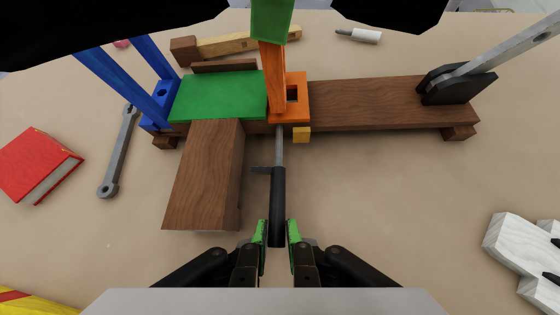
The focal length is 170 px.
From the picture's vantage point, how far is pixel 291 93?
218 mm

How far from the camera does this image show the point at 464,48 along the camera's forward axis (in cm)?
26.9

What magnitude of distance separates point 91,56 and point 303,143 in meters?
0.203

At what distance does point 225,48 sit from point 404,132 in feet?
1.022

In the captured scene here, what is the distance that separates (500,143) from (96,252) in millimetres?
473

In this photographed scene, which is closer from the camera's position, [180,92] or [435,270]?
[435,270]

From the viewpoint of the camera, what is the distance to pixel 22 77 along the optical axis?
0.329 m

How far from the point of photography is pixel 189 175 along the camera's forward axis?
0.157m

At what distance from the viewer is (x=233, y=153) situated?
0.165 meters

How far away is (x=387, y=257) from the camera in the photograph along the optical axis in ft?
0.520

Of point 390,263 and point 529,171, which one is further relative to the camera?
point 529,171

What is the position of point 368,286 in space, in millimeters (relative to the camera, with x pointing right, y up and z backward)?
(41, -59, -77)

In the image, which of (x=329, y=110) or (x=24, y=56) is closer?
(x=24, y=56)

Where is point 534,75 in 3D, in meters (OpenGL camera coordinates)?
(0.359, 0.116, -0.236)

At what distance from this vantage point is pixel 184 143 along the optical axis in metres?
0.232

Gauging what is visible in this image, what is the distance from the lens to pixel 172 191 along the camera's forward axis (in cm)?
15.1

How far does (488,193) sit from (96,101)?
1.816 ft
